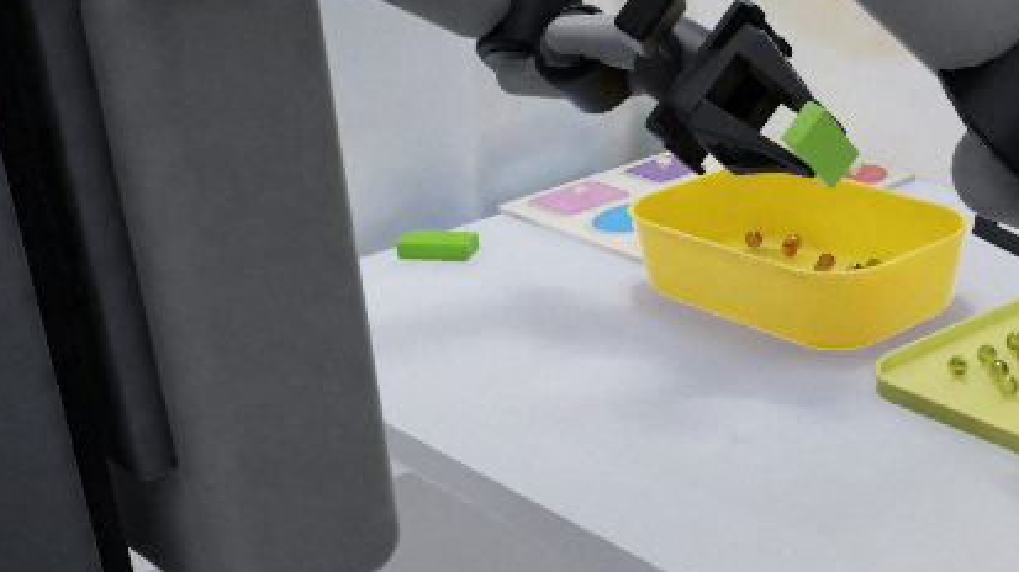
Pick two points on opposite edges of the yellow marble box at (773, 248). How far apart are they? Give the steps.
True size: about 24.6 cm
Edges: (629, 213), (954, 294)
Size in the image = sqrt((954 - 629)^2 + (294 - 213)^2) = 335 px
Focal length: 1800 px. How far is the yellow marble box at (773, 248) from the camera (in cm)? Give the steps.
Depth = focal length * true size / size in the image = 1800 * 24.6 / 335 = 132.2 cm
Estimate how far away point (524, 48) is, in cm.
119.6
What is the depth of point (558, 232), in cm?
142.6
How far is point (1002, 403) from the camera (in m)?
1.096
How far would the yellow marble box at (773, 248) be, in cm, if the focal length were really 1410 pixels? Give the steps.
Depth = focal length * true size / size in the image = 1410 * 24.6 / 335 = 103.5 cm
